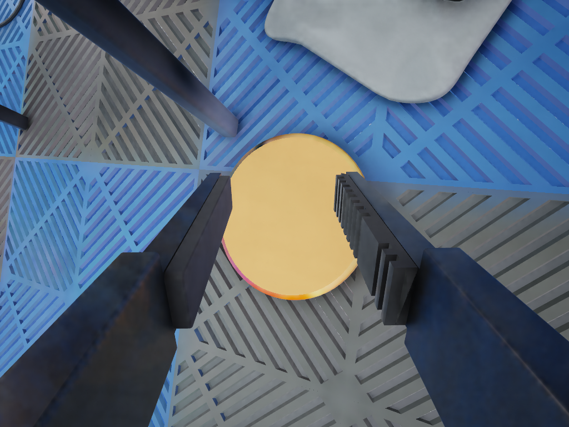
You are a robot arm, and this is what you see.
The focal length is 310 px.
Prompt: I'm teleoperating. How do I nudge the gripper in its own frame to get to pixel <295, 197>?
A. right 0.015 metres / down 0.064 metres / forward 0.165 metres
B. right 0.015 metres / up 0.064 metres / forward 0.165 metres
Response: A. right 0.015 metres / down 0.064 metres / forward 0.165 metres

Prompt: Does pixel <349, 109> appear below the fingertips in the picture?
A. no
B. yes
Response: A. no

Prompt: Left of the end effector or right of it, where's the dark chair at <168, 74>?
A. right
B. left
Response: B. left

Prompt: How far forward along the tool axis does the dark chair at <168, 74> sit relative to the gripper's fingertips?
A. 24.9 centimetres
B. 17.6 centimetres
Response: B. 17.6 centimetres

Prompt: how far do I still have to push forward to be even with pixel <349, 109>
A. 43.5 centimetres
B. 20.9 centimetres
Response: B. 20.9 centimetres

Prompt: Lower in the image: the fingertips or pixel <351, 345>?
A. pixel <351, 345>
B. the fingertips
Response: A. pixel <351, 345>

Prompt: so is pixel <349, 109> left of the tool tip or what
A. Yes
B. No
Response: B. No

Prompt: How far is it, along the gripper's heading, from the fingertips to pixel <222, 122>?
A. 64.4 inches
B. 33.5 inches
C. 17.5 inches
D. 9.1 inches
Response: D. 9.1 inches

